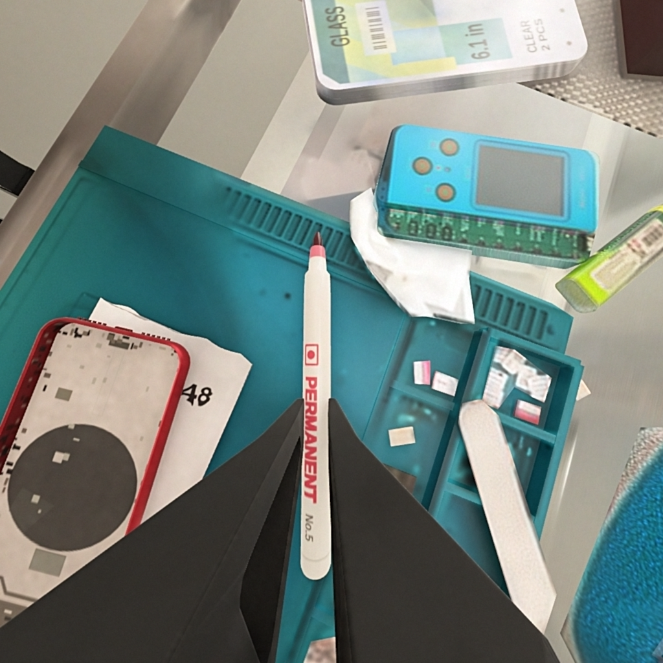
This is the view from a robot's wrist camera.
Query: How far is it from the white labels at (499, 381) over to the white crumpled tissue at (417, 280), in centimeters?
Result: 6.7 cm
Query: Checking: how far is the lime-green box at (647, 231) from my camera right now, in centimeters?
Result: 11.9 cm
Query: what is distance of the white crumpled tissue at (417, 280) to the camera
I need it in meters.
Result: 0.111 m
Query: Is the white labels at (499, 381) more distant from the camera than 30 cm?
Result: No
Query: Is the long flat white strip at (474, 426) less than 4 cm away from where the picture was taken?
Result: No
